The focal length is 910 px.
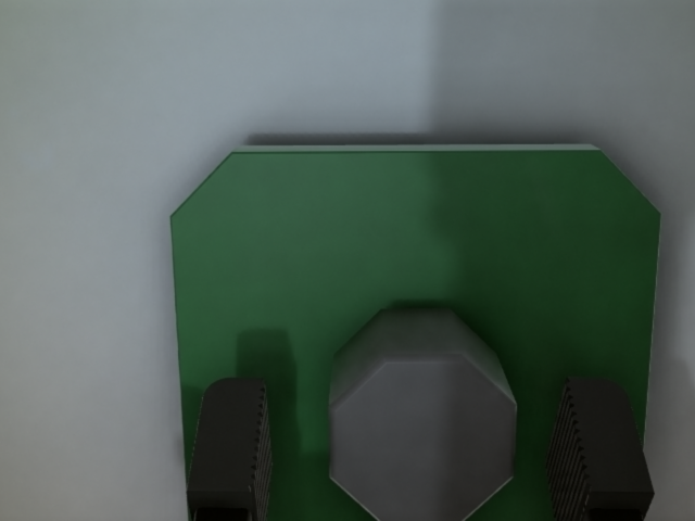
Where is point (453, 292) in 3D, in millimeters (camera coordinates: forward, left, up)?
(132, -15, -5)

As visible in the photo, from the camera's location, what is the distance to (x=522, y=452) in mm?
138

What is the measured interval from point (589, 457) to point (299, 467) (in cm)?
4.9

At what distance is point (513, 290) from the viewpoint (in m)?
0.132

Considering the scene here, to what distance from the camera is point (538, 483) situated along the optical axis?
139mm

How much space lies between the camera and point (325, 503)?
14.0cm

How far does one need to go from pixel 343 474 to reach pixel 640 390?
4.8cm

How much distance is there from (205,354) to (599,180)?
62 millimetres

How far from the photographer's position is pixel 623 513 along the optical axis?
10.5cm

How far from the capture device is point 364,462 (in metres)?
0.117

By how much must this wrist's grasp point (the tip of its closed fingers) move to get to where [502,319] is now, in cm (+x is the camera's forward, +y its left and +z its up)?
(0.9, -1.4, 1.2)

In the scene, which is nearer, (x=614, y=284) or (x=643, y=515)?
(x=643, y=515)

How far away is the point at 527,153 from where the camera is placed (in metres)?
0.127

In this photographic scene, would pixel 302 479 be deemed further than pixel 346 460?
Yes

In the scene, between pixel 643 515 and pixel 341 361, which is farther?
pixel 341 361

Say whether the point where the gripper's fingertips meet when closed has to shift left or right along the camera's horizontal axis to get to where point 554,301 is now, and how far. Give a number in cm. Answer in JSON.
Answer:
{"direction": "right", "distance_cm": 2.1}

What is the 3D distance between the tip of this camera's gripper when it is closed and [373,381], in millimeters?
12

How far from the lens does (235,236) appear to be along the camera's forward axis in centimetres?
13.0

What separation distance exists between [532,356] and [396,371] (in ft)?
0.096

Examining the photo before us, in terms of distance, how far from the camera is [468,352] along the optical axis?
0.386 ft

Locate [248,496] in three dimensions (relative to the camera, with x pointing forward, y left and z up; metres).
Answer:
(0.106, 0.011, -0.027)

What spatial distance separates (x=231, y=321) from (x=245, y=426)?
25mm

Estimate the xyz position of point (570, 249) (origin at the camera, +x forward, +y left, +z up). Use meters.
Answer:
(0.130, -0.032, 0.002)
